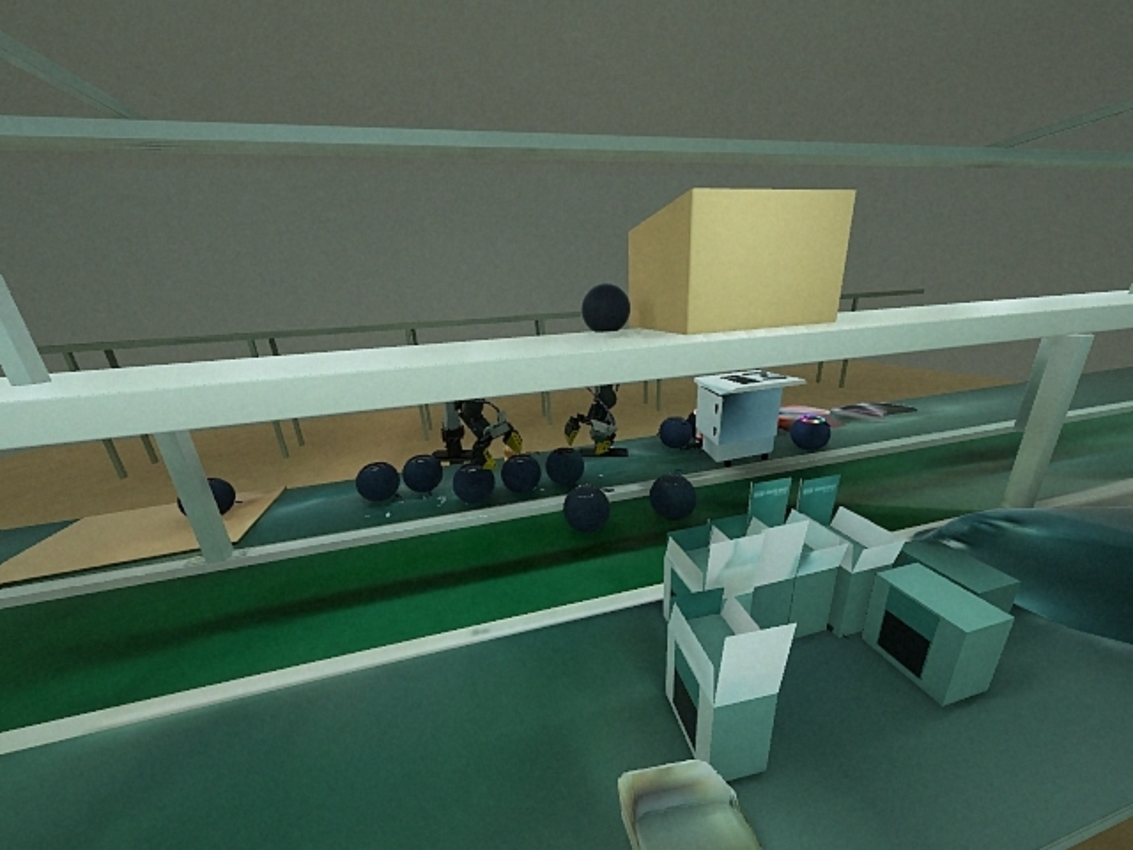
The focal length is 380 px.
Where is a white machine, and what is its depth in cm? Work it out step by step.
Location: (753, 418)
Endpoints: (750, 371), (752, 454)
Apparent span = sqrt((752 - 750)**2 + (454 - 371)**2) = 83 px
True span ~ 30.2 cm
Distance from the camera = focal length * true span / apparent span = 380 * 30.2 / 83 = 138.3 cm
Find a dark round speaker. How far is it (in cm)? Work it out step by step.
Location: (601, 316)
Endpoints: (580, 308), (629, 308)
Apparent span = 629 - 580 = 49 px
True span ~ 12.2 cm
Distance from the camera = focal length * true span / apparent span = 380 * 12.2 / 49 = 94.6 cm
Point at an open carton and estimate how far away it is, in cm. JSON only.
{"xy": [864, 562], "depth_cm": 60.3}
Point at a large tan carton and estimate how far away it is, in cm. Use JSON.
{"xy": [682, 252], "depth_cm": 73.4}
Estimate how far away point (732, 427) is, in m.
1.271
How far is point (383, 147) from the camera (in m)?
1.002
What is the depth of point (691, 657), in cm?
47.1
